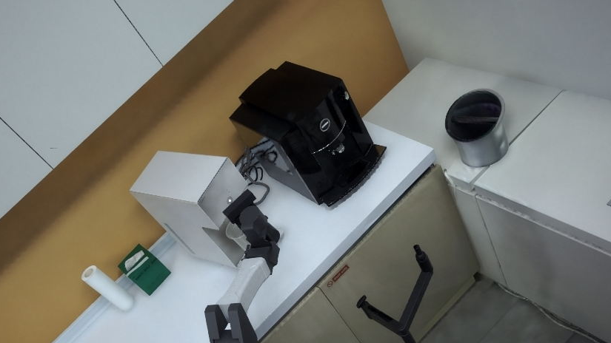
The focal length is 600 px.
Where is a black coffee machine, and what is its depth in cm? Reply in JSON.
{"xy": [291, 114], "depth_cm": 179.5}
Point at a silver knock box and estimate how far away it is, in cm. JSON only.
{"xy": [483, 127], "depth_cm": 196.4}
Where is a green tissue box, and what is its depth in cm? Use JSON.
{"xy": [146, 274], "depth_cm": 210.6}
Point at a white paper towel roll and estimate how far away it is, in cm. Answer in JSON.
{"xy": [127, 302], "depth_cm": 214.0}
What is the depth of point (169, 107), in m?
2.051
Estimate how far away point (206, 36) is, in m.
2.011
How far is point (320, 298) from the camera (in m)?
1.929
